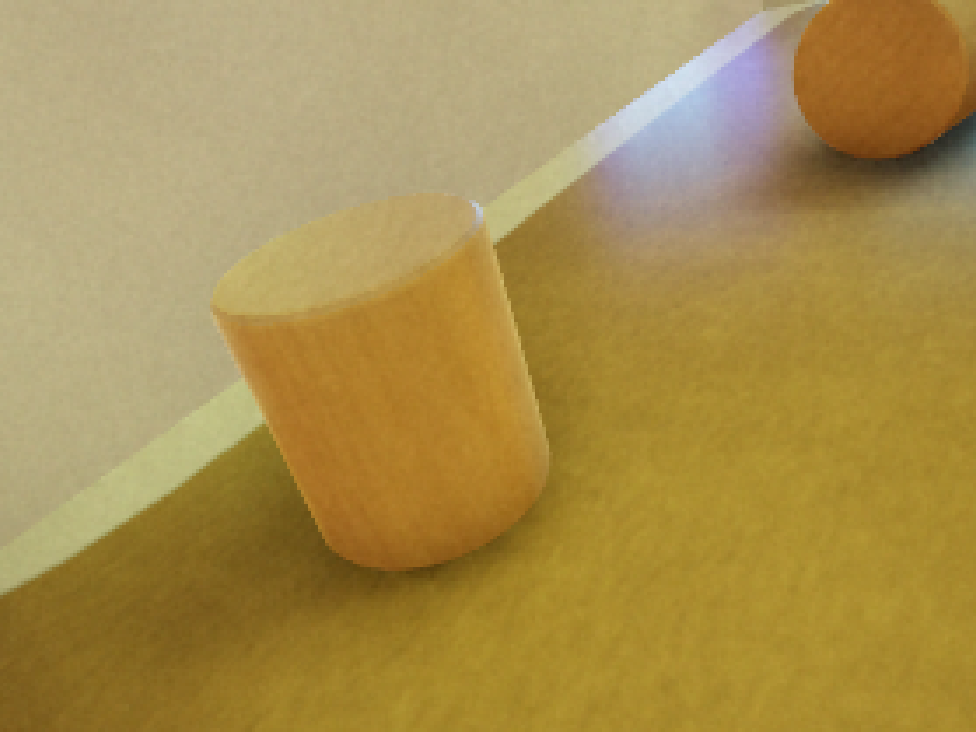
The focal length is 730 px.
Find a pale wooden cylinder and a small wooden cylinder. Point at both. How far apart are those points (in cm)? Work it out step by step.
Pale wooden cylinder: at (918, 12), depth ≈ 11.2 cm
Small wooden cylinder: at (372, 401), depth ≈ 6.5 cm
Offset in the image plane ≈ 9.7 cm
Depth offset = 11.2 − 6.5 = 4.7 cm
Distance = √(offset in the image plane² + depth offset²) = √(9.7² + 4.7²) = 10.8 cm
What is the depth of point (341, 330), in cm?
6.1
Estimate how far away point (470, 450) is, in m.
0.070
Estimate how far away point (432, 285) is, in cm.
6.3
